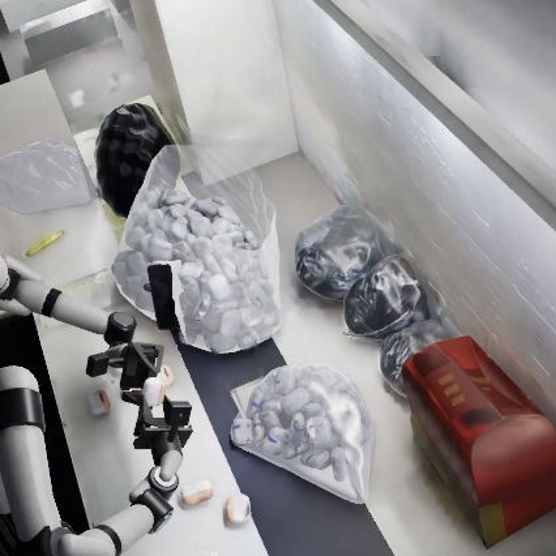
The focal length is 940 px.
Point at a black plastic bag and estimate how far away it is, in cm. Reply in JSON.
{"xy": [321, 261], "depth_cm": 205.9}
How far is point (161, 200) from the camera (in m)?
2.29
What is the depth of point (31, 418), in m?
1.45
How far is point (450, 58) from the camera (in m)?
1.43
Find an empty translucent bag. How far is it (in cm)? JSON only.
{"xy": [61, 172], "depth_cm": 266.7}
